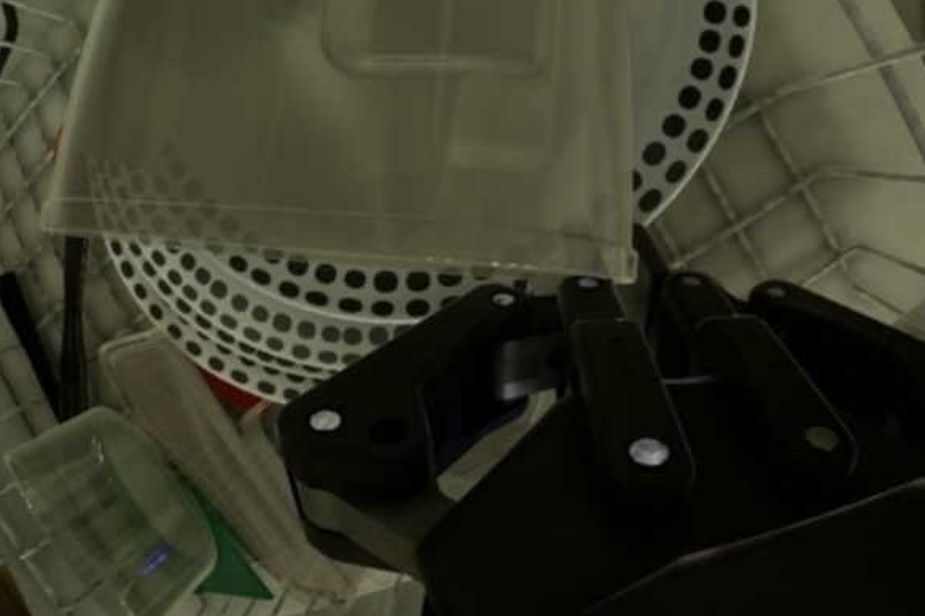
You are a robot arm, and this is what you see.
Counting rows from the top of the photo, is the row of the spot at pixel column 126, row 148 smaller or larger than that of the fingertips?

smaller

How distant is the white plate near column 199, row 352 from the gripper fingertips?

18.6cm

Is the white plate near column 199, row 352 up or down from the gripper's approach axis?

down

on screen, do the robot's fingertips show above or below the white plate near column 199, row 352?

above

